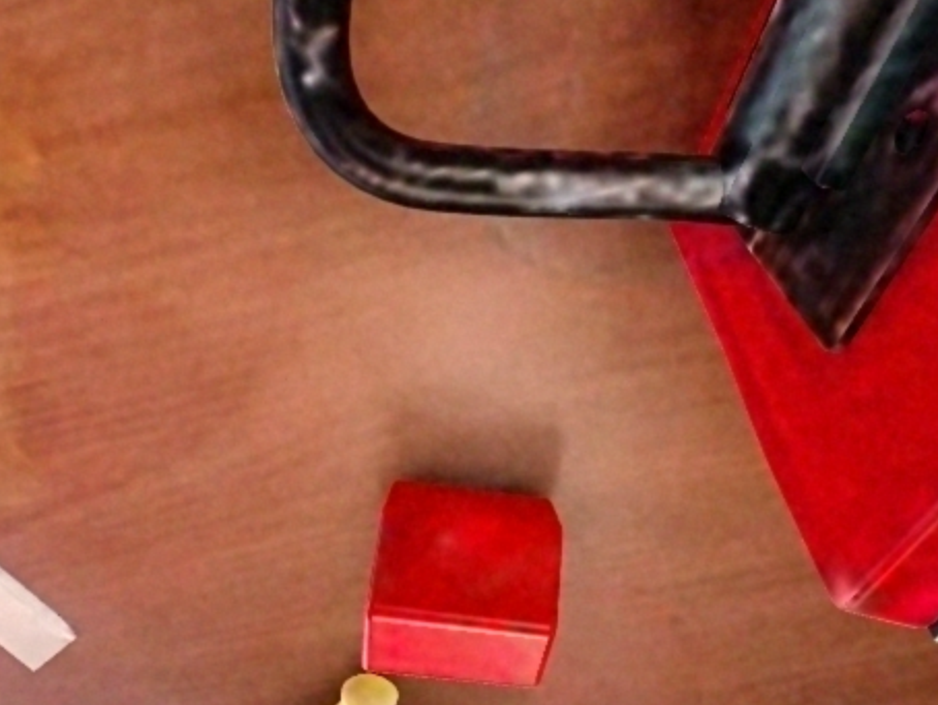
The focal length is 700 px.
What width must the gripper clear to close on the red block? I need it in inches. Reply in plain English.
Just about 1.5 inches.
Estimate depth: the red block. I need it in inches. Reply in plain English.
The depth is 5.5 inches.
